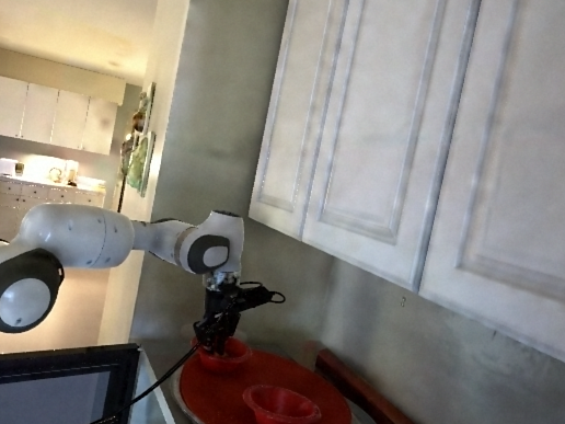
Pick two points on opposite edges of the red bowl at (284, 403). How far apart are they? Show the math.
Real span ≈ 12.7 cm
Edge pixels: (243, 398), (308, 423)
Span in pixels = √((308 − 243)² + (423 − 398)²) = 70 px
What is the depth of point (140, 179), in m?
1.388
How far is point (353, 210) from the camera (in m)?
0.730
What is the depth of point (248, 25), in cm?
118.5
